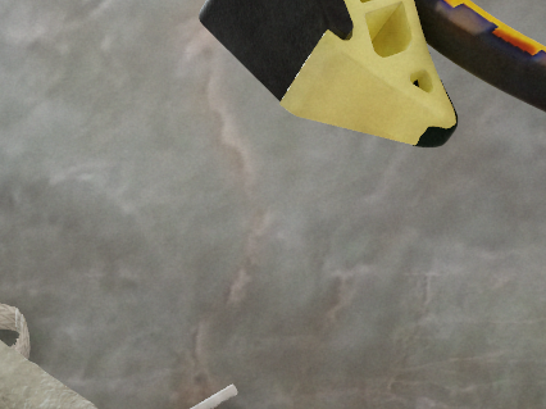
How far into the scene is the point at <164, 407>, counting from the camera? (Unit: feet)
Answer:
4.0
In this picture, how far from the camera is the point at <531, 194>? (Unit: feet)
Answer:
4.2
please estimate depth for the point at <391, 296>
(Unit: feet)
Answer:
4.1
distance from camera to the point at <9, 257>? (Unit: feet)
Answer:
4.1
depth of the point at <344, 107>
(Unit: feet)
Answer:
3.8
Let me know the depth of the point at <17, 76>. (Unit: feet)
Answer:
4.4
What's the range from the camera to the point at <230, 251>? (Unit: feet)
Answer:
4.1
